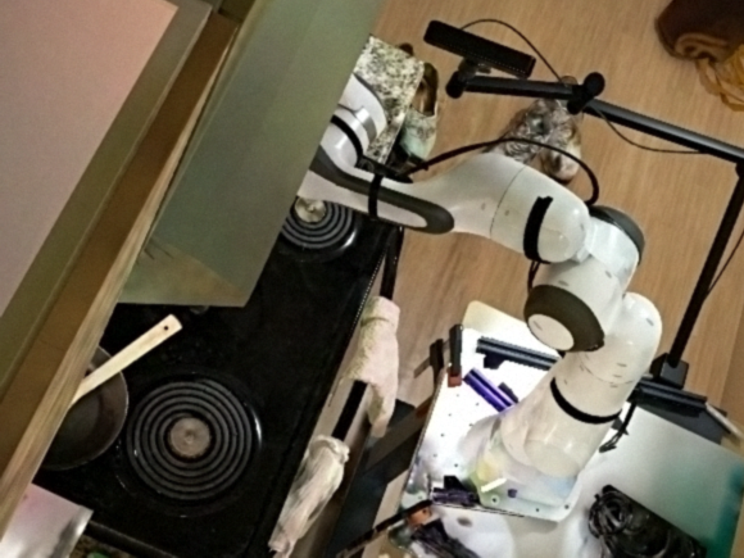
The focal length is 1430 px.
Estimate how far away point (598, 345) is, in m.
1.915
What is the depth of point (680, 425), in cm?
266.9
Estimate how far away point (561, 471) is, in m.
2.123
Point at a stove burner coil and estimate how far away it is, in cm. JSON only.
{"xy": [187, 436], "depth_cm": 217.9}
